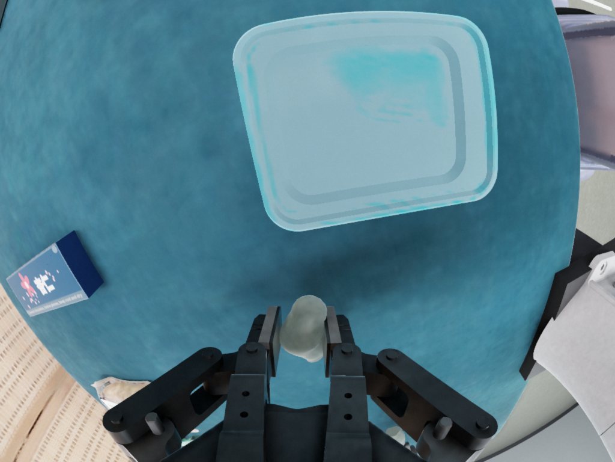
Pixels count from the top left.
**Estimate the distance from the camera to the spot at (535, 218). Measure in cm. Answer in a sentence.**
It's roughly 15.9 cm from the lens.

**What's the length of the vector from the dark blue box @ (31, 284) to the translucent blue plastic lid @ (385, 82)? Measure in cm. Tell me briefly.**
Looks like 34.4 cm.

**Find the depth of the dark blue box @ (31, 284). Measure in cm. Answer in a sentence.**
It's 15.8 cm away.

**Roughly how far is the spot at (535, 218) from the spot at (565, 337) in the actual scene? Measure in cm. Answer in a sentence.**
That's roughly 14.4 cm.

